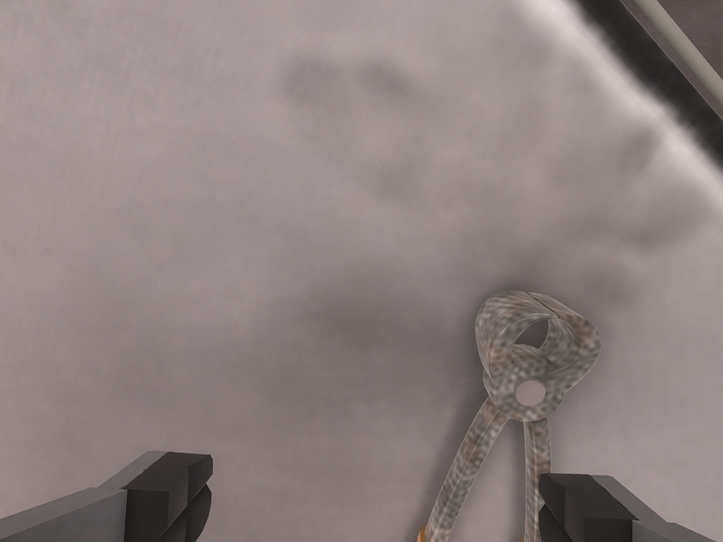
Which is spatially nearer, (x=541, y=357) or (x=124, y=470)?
(x=124, y=470)

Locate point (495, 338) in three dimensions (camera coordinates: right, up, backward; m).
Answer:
(0.039, -0.021, -0.096)

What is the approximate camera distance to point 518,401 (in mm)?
104

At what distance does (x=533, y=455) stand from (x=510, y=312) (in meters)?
0.053

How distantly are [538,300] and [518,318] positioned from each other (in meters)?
0.017

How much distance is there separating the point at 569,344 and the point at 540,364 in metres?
0.011

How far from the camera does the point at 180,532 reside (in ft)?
0.229

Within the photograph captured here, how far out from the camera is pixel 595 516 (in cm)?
6.1

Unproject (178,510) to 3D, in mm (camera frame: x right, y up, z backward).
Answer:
(-37, -49, -69)

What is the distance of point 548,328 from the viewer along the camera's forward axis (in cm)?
11.3

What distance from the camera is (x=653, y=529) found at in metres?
0.058

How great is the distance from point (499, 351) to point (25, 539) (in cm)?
10.5

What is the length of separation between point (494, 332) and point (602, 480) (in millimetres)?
39

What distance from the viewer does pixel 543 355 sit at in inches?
4.18

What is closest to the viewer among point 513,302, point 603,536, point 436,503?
point 603,536

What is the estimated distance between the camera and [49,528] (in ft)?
0.183

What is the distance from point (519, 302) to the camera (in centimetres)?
10.1

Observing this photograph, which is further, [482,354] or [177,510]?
[482,354]

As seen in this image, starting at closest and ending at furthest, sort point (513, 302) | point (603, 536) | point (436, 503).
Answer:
point (603, 536), point (513, 302), point (436, 503)

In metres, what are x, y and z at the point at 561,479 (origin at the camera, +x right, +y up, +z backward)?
(0.044, -0.046, -0.073)

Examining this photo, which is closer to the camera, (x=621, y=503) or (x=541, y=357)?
(x=621, y=503)

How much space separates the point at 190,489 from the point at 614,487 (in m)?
0.091

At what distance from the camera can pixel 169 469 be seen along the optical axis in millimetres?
73
